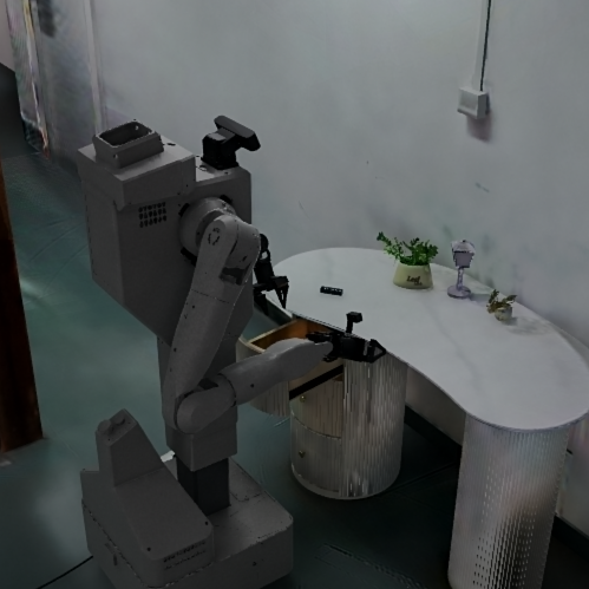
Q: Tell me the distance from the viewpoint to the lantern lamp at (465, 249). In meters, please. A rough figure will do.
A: Roughly 2.9 m.
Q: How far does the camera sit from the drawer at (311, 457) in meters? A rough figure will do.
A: Roughly 3.3 m.
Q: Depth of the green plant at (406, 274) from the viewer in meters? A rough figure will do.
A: Roughly 3.1 m.
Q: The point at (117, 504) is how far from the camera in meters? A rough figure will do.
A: Roughly 2.6 m.
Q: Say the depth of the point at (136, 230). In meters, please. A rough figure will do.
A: Roughly 2.3 m.
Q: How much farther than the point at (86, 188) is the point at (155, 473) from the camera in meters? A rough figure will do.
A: Roughly 0.4 m.
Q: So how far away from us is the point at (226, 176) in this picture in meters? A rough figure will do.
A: Roughly 2.4 m.
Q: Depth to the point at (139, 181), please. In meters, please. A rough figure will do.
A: Roughly 2.2 m.
